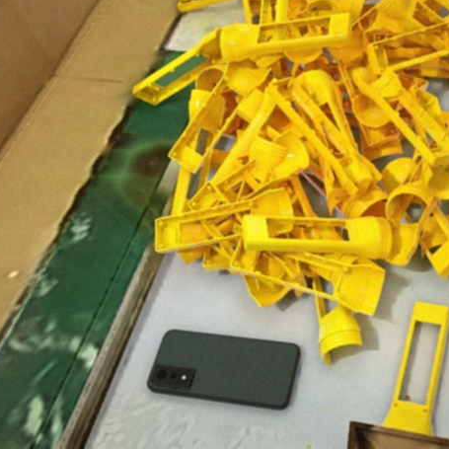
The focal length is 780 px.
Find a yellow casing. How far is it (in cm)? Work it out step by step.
Pixel: (367, 229)
Endpoints: (242, 235), (391, 238)
Apparent size = sqrt((391 - 242)^2 + (238 - 235)^2) = 149 px
Actual size ≈ 16.4 cm
Distance = focal length * actual size / apparent size = 780 * 16.4 / 149 = 85.9 cm
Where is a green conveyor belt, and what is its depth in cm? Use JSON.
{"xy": [25, 360], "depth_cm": 83.4}
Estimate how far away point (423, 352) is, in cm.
81.7
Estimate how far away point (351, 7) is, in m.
1.095
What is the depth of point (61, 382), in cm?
81.1
